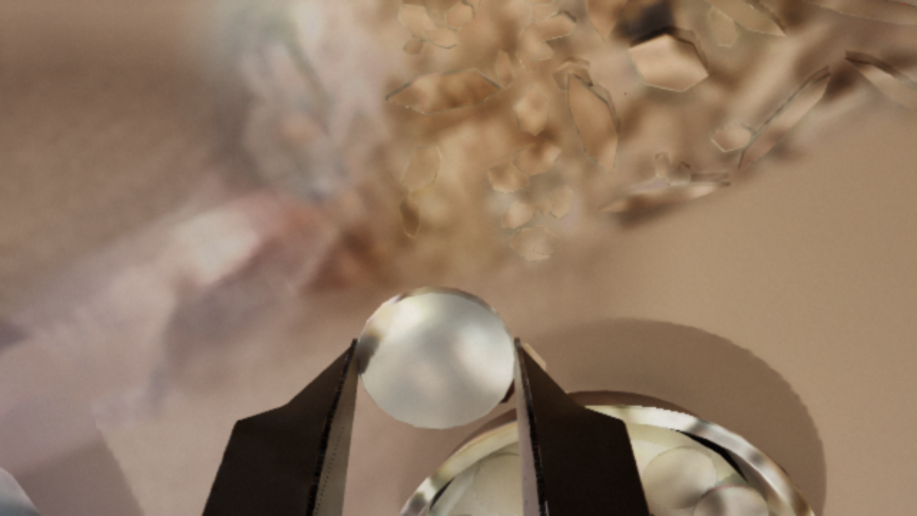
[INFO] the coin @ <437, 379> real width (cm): 2.4
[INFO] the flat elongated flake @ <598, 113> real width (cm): 1.1
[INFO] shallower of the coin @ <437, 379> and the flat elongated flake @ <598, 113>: coin
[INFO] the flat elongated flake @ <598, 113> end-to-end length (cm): 2.9
